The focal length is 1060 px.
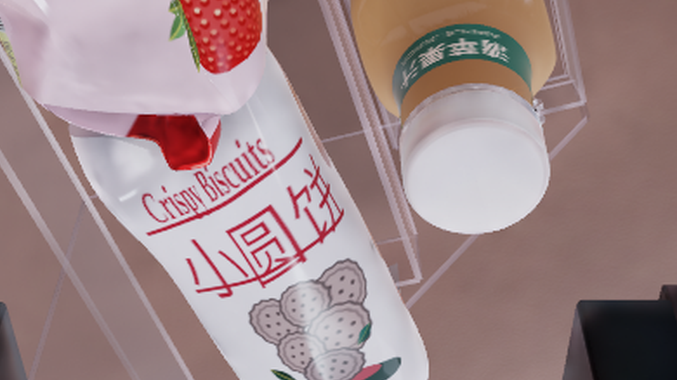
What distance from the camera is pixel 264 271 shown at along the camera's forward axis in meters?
0.285

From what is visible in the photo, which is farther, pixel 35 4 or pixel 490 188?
pixel 490 188

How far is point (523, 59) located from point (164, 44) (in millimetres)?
115

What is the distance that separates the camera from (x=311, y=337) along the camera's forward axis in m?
0.305

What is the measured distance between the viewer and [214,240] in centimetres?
27.7

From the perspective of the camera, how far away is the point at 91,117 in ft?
0.846

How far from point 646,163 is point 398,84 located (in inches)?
8.68

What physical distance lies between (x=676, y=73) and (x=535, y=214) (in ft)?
0.311

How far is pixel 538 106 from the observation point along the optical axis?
438mm

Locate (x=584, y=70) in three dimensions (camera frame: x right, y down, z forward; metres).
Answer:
(0.106, -0.051, 0.452)

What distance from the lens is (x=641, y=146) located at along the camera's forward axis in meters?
0.478

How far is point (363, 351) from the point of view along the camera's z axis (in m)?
0.317

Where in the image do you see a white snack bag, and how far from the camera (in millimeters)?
(311, 257), 289 millimeters

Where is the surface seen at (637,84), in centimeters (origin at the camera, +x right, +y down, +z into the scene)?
(13.0, -4.6, 45.6)

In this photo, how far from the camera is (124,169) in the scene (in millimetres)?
267

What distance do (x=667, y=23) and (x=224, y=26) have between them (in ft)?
0.851

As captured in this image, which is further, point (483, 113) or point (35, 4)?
point (483, 113)
